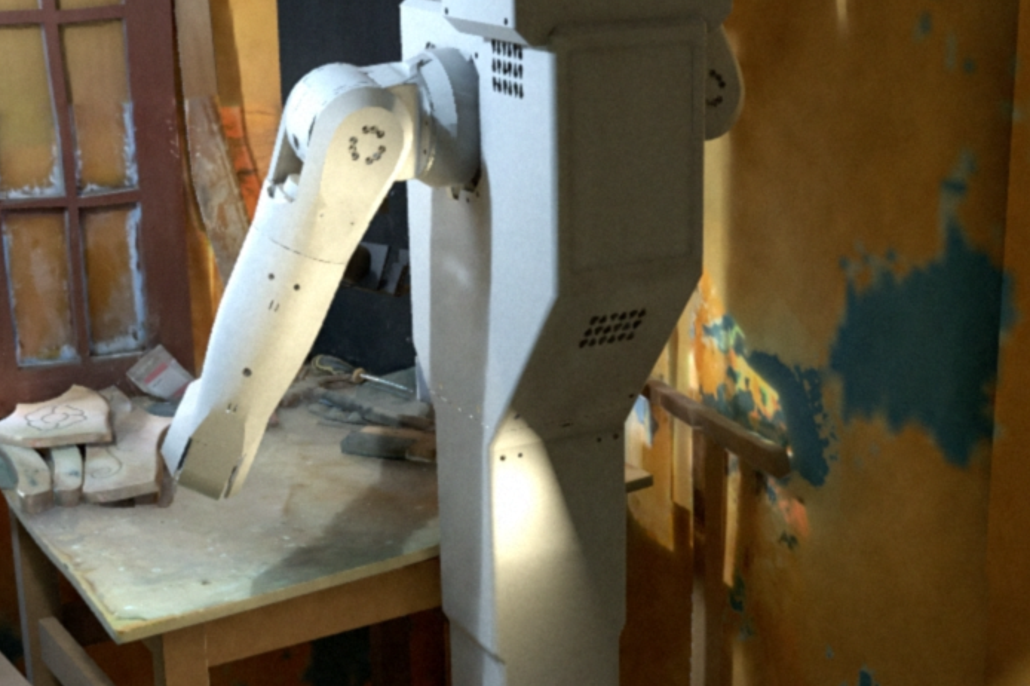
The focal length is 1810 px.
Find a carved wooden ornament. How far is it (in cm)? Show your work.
Location: (82, 416)
Opposite edges: (1, 421), (111, 411)
Apparent size = √((111 - 1)² + (421 - 411)²) = 110 px
Real size ≈ 15.8 cm
Depth = focal length · real size / apparent size = 1810 · 15.8 / 110 = 260.0 cm
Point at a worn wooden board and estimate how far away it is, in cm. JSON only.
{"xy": [211, 137], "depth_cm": 284.1}
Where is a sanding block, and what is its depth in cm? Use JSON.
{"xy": [368, 443], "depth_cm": 267.9}
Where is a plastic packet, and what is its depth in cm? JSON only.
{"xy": [159, 366], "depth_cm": 288.7}
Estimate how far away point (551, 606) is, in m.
2.184
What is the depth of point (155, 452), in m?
2.588
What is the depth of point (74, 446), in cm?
264.3
